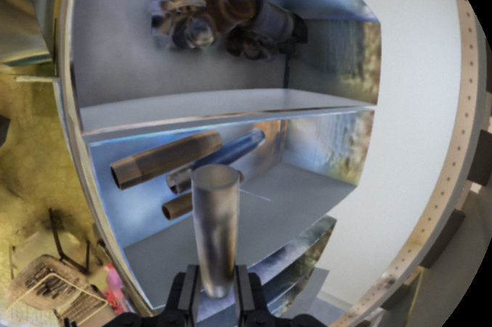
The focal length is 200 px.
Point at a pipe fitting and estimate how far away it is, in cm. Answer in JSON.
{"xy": [160, 9], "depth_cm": 11.2}
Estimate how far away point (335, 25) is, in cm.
22.5
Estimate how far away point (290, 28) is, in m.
0.160
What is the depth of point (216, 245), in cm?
8.2
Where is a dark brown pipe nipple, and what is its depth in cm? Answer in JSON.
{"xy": [181, 152], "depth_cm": 15.4}
